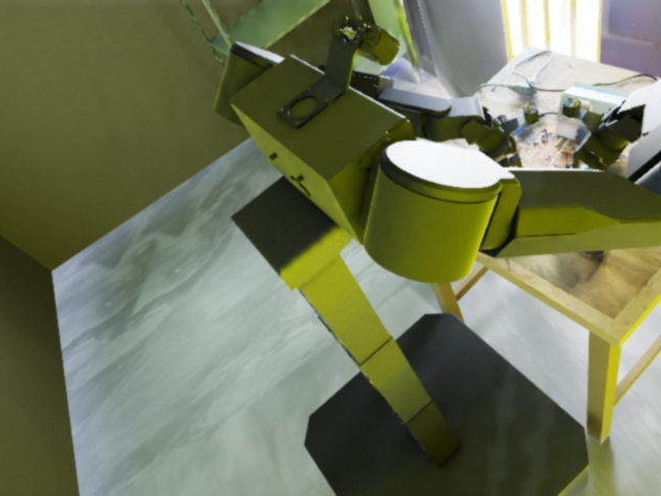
Query: Give me the depth of the surface at (426,119). Use m. Return JSON.
Result: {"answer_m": 1.01}
Query: Estimate depth: the surface at (428,445). Use m. Return JSON.
Result: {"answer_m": 1.21}
Query: How far away does the surface at (485,464) sit from the point where this was shot? Use m. Return JSON.
Result: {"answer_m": 1.29}
Query: depth of the surface at (503,476)
Use m. Return JSON.
Result: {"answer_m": 1.26}
Query: Tell me which of the surface at (334,439) and the surface at (615,153) is more distant from the lens. Return JSON.
Result: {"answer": "surface at (334,439)"}
Query: please estimate depth for the surface at (251,237)
Use m. Return JSON.
Result: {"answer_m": 0.69}
Query: Work out how far the surface at (426,119) is from the surface at (615,153). Use m. Return JSON.
Result: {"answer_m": 0.36}
